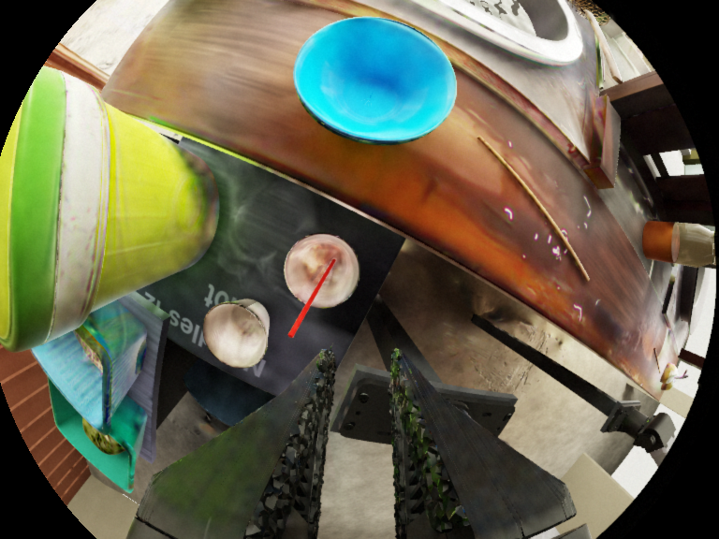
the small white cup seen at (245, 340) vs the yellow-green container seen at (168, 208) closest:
the yellow-green container
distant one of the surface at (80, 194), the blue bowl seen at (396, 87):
the blue bowl seen at (396, 87)
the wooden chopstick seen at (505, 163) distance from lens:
9 in
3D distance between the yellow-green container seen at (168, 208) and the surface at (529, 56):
18 in
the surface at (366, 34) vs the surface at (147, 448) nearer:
the surface at (366, 34)
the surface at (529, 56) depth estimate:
8 in
